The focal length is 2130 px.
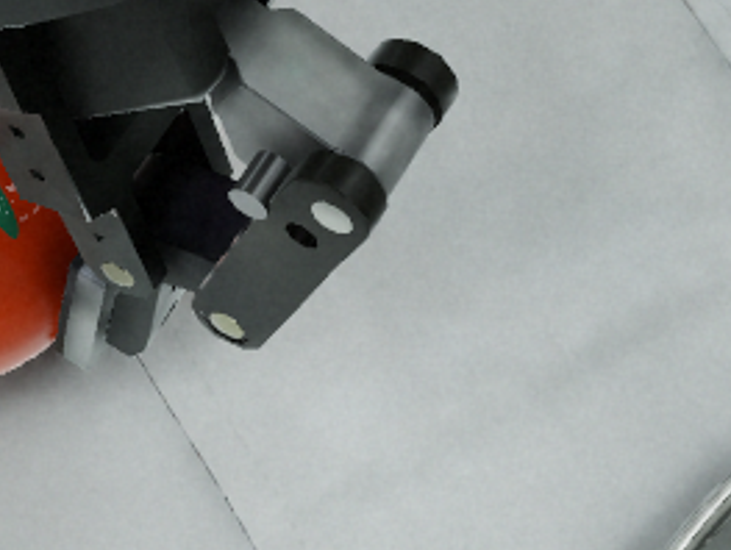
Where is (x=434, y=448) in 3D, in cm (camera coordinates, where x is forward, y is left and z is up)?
(36.4, -1.2, -2.9)

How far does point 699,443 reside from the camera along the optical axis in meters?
0.374

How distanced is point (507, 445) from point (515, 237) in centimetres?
4.0

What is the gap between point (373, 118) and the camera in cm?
26.0

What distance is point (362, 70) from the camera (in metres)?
0.263

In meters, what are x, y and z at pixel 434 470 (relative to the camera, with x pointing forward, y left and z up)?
(0.363, -0.012, -0.033)

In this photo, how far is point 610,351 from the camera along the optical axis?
0.378m

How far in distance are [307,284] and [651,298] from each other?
0.390 ft

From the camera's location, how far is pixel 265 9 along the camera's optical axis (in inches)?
10.26

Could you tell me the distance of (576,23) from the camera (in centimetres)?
40.6

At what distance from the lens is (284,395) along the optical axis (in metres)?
0.363

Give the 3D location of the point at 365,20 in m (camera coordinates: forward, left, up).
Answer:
(0.397, 0.000, 0.048)

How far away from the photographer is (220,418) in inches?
14.14

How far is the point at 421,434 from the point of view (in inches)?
14.28
